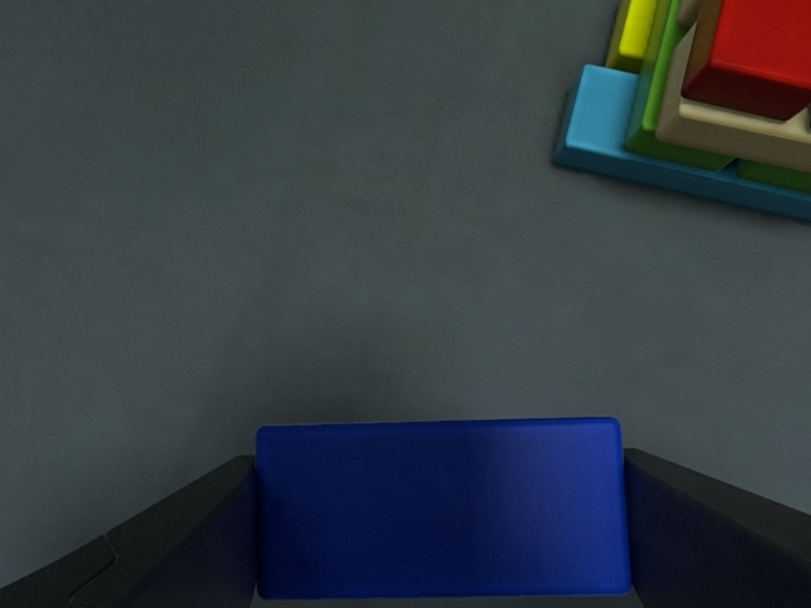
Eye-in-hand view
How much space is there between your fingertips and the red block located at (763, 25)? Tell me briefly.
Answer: The distance separating the red block located at (763, 25) from the fingertips is 12.6 cm.
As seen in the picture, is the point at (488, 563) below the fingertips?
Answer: Yes.
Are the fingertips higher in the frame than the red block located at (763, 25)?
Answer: No.
